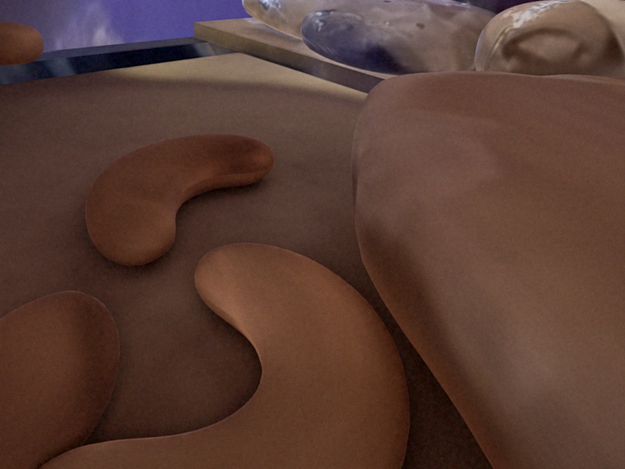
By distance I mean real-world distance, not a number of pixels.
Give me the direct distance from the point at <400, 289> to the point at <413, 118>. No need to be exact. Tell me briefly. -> Close to 5 cm.
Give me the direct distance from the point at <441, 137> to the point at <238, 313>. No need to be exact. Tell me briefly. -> Close to 7 cm.
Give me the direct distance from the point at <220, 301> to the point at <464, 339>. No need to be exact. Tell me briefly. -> Close to 7 cm.
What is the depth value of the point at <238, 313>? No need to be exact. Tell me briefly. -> About 12 cm from the camera.
